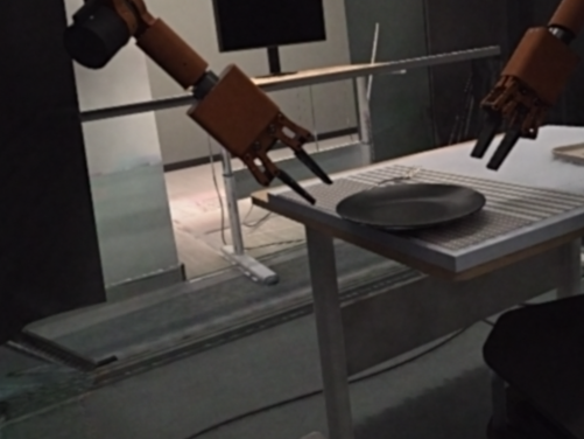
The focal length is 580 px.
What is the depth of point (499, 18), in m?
2.21
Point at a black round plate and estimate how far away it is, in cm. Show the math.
Pixel: (382, 214)
Endpoints: (335, 207), (481, 207)
Span in pixels = 481 − 335 = 146 px
Physical span ≈ 20.0 cm
Distance from the camera = focal length × physical span ÷ span in pixels = 580 × 20.0 ÷ 146 = 79.5 cm
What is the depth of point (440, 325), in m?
1.24
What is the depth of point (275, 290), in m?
2.20
